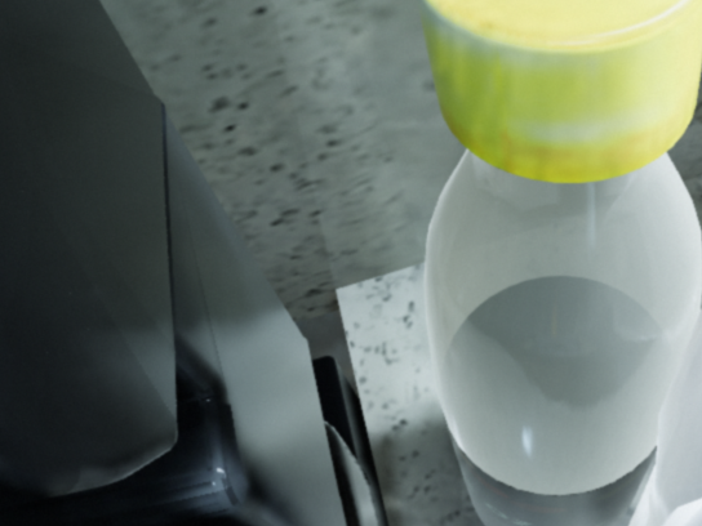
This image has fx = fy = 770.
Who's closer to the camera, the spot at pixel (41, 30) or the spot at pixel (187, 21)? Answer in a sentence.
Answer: Comparing the spot at pixel (41, 30) with the spot at pixel (187, 21), the nearer to the camera is the spot at pixel (41, 30).
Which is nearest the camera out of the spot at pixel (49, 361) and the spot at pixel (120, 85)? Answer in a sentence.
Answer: Looking at the spot at pixel (49, 361) and the spot at pixel (120, 85), the camera sits closer to the spot at pixel (49, 361).
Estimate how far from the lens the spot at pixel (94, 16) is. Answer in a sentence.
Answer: The spot at pixel (94, 16) lies at roughly 10.8 cm from the camera.
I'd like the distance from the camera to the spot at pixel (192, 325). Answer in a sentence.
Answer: The depth at the spot at pixel (192, 325) is 11.6 cm.
